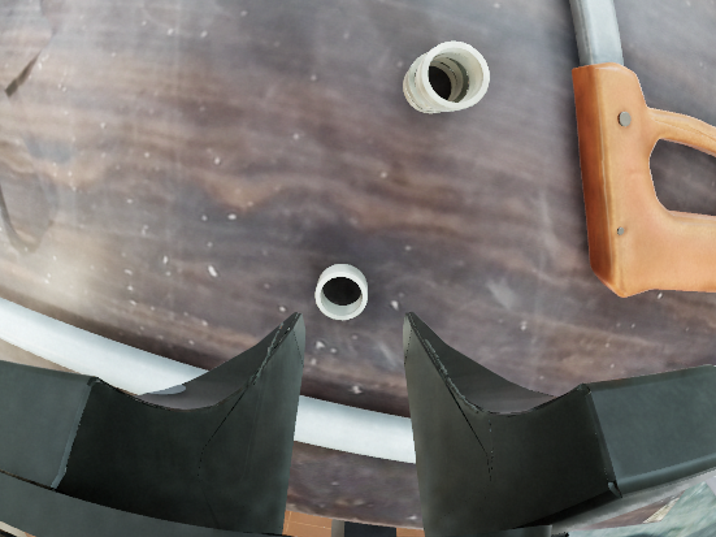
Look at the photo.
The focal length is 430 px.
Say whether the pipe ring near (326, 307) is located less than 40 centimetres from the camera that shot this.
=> yes
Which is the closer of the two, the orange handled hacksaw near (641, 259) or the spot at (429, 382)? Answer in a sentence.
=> Comparing the orange handled hacksaw near (641, 259) and the spot at (429, 382), the smaller distance from the camera belongs to the spot at (429, 382).
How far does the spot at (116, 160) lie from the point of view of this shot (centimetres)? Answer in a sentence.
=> From the viewpoint of this photo, the spot at (116, 160) is 16.4 centimetres away.
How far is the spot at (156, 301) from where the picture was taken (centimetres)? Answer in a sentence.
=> The estimated depth of the spot at (156, 301) from the camera is 18.6 centimetres.
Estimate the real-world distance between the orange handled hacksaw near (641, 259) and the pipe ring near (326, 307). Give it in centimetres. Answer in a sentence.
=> distance from the orange handled hacksaw near (641, 259) to the pipe ring near (326, 307) is roughly 13.6 centimetres
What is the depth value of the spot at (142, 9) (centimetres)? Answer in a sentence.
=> The estimated depth of the spot at (142, 9) from the camera is 14.3 centimetres.
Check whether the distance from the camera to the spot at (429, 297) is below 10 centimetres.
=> no
